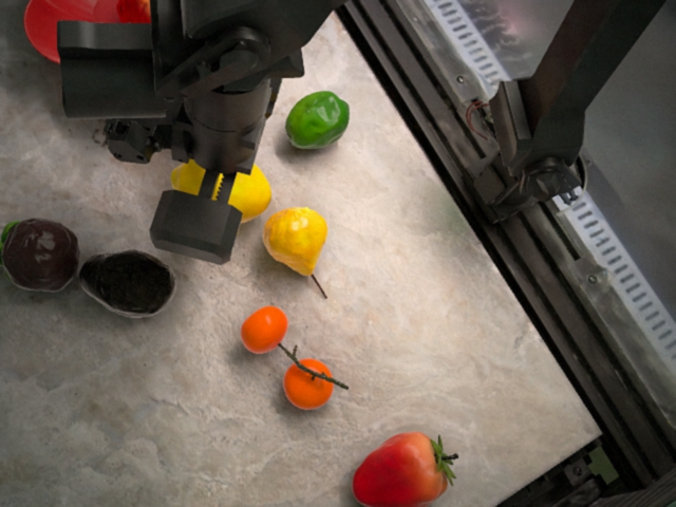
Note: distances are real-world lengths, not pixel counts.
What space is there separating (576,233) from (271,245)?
0.322 meters

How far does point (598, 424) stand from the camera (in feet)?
2.176

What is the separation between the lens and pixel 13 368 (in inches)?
22.17

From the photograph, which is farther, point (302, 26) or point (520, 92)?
point (520, 92)

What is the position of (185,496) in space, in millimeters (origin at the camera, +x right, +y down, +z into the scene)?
(-123, 197, 554)

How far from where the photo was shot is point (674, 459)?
65.2 cm

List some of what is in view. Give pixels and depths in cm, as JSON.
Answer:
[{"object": "red orange fruit", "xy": [423, 461], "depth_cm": 54.9}, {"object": "dark purple round fruit", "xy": [34, 252], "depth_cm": 53.9}, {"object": "dark avocado", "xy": [124, 293], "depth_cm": 54.9}, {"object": "small orange fruits", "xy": [312, 379], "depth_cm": 57.4}, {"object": "green lime", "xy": [324, 117], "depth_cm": 64.8}, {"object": "small yellow fruit", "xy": [306, 239], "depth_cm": 60.0}]

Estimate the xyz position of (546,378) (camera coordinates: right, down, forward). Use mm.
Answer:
(197, 118, 649)

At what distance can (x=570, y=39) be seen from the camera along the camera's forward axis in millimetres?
472

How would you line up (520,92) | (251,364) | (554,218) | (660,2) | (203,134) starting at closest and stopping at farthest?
(660,2) < (203,134) < (520,92) < (251,364) < (554,218)

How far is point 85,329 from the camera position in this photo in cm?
58.5

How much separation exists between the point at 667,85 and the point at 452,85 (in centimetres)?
26.7

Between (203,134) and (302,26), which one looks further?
(203,134)

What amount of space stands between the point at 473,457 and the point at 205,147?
0.356m

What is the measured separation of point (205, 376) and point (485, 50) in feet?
1.542

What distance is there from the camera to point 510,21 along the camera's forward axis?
0.790 metres

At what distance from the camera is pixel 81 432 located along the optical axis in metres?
0.556

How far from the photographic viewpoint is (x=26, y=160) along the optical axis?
627 mm
